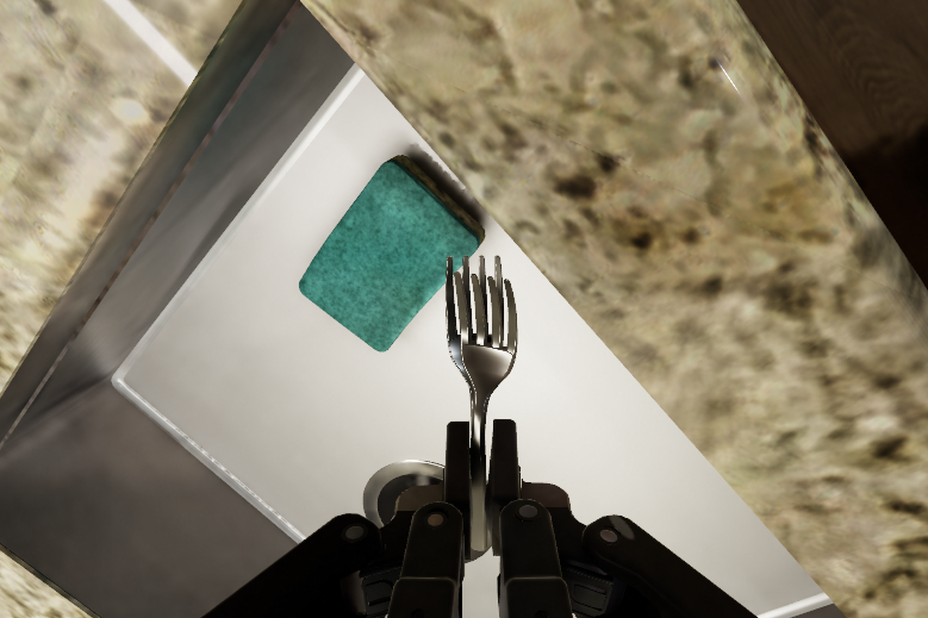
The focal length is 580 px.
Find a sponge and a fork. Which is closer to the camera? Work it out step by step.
Sponge: at (396, 211), depth ≈ 33.3 cm
Fork: at (474, 360), depth ≈ 15.7 cm
Compare the depths: 15.7 < 33.3
Closer: fork
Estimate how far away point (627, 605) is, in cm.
13.9
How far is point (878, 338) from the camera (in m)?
0.19
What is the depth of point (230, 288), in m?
0.41
